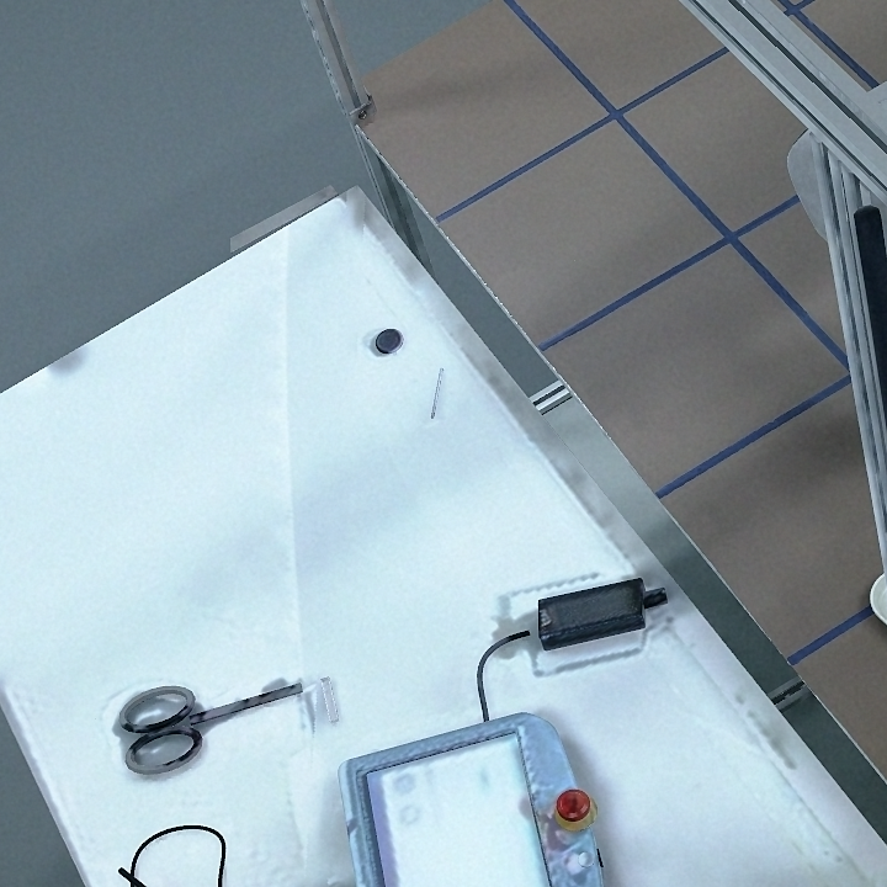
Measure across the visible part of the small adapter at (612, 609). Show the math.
Real size ≈ 13.2 cm
Opposite edges: (538, 626), (667, 597)
Size in pixels = √((667 - 538)² + (626 - 597)²) = 132 px
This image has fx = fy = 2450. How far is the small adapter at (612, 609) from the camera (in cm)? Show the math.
Distance from the camera = focal length × real size / size in pixels = 2450 × 13.2 / 132 = 245.0 cm
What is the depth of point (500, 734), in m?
2.404
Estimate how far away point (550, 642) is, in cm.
247.7
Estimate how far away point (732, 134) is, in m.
2.717
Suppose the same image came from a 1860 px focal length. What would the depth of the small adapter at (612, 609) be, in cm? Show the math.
Distance from the camera = focal length × real size / size in pixels = 1860 × 13.2 / 132 = 186.0 cm
